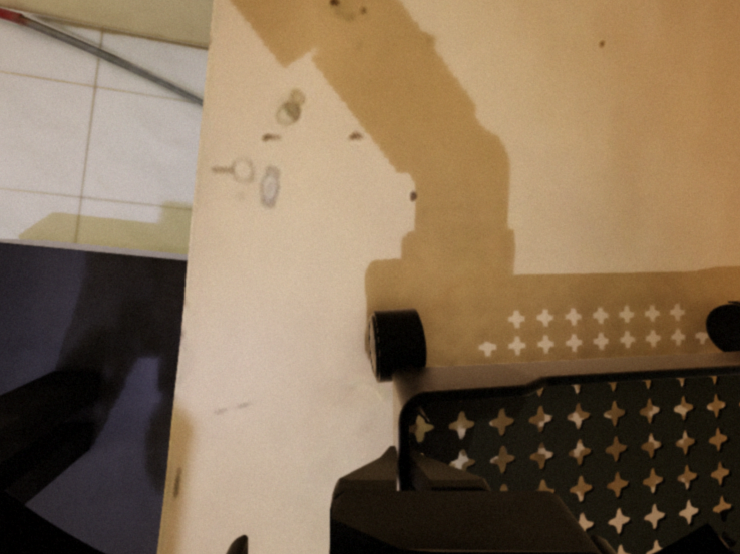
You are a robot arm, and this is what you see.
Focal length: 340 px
The black caster wheel seen at column 391, row 328 sits three inches from the gripper's fingertips.
